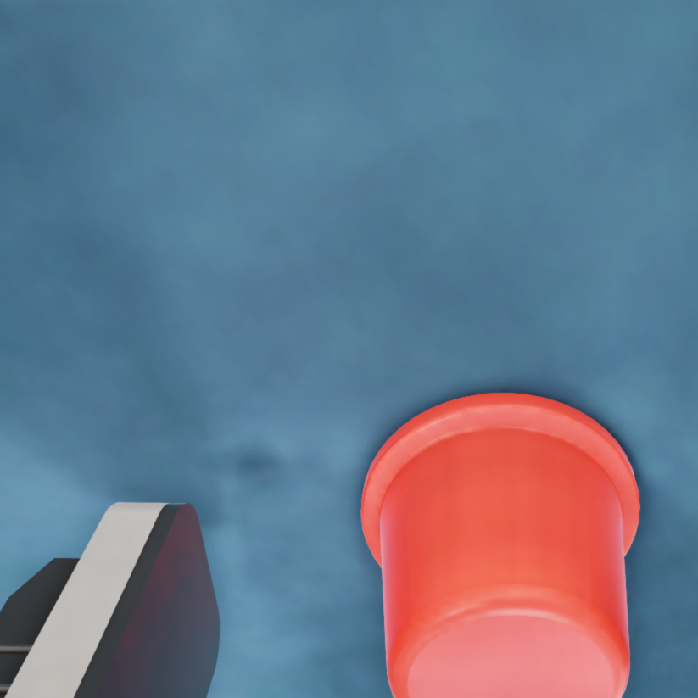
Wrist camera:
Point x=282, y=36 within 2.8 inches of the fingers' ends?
yes
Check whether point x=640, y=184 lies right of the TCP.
yes
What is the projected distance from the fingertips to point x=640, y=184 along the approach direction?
0.6 inches
